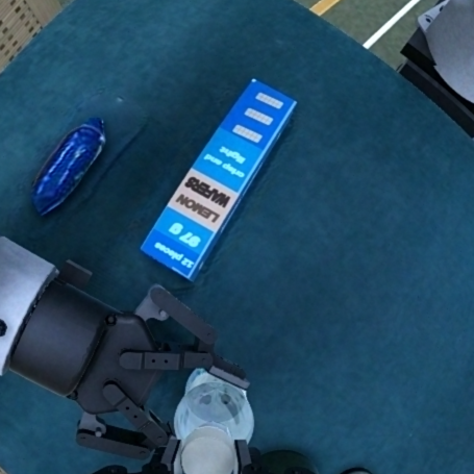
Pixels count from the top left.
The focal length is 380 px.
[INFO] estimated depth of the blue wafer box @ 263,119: 34 centimetres
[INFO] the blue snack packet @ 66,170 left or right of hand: Left
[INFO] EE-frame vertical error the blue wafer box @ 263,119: Up 26 centimetres
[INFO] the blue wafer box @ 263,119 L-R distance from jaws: Right 5 centimetres
